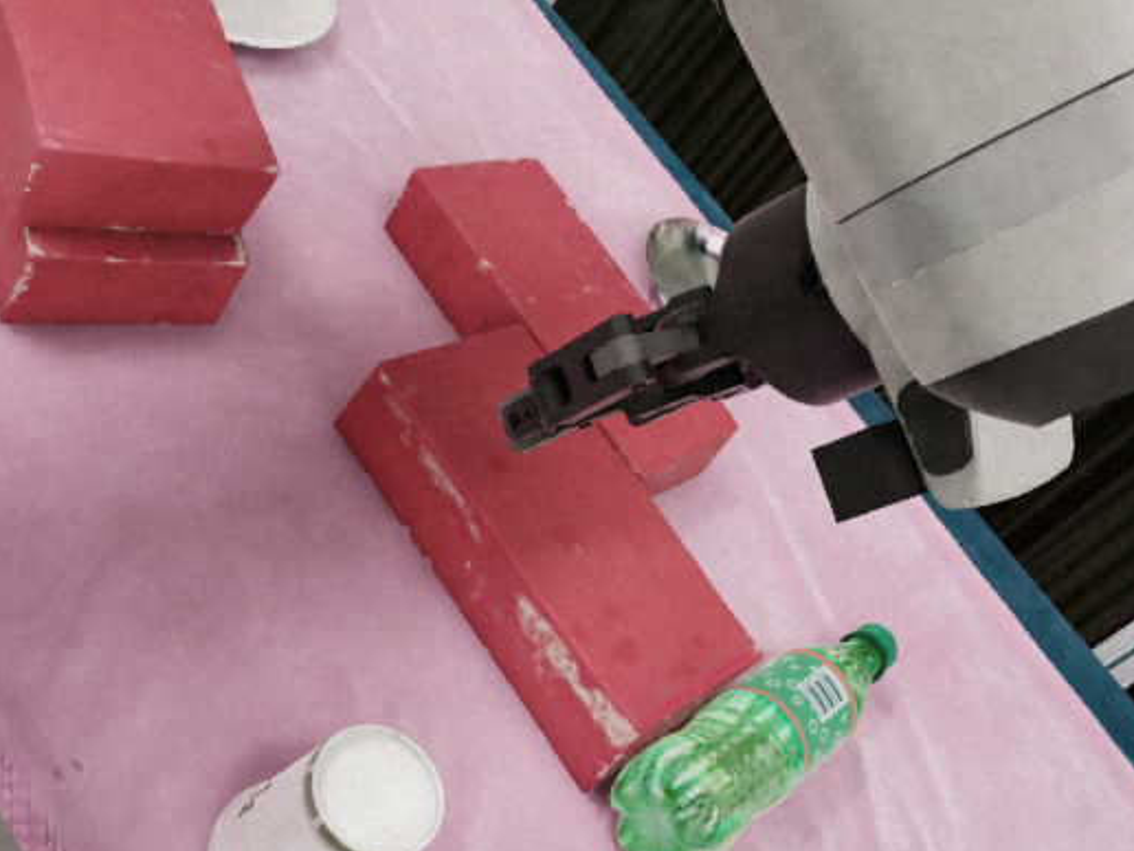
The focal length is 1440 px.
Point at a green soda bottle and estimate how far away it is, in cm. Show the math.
Pixel: (713, 801)
Endpoints: (711, 701), (791, 791)
Apparent size = √((791 − 711)² + (791 − 701)²) = 120 px
True size ≈ 6.2 cm
Distance from the camera = focal length × true size ÷ apparent size = 1440 × 6.2 ÷ 120 = 74.4 cm
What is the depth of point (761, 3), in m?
0.339
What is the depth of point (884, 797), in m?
0.849
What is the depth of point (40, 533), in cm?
64.5
